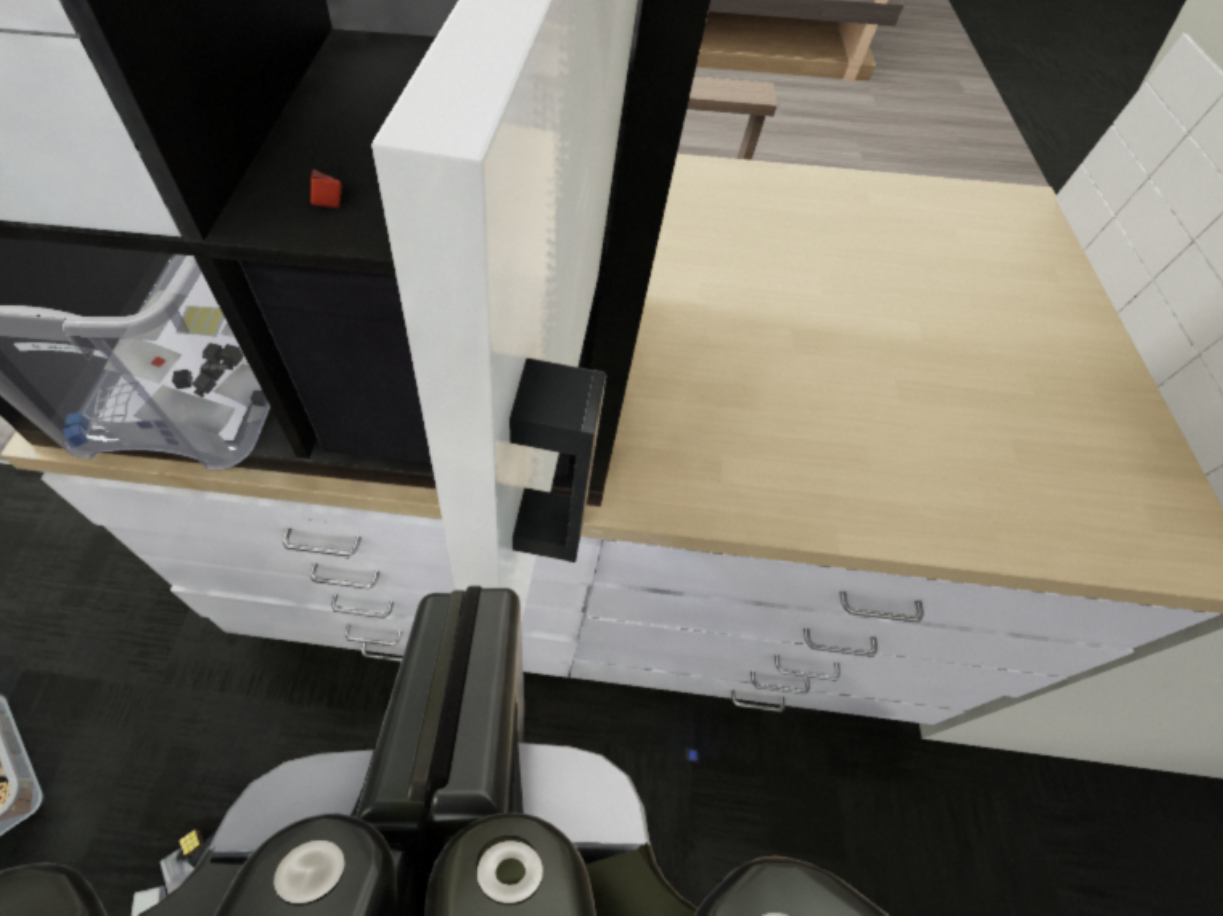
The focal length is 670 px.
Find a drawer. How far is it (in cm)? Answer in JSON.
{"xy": [642, 598], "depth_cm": 102.5}
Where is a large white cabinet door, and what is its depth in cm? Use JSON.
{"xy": [482, 153], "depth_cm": 9.0}
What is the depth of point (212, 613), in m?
1.368
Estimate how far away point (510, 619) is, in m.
0.083
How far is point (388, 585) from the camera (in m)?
1.128
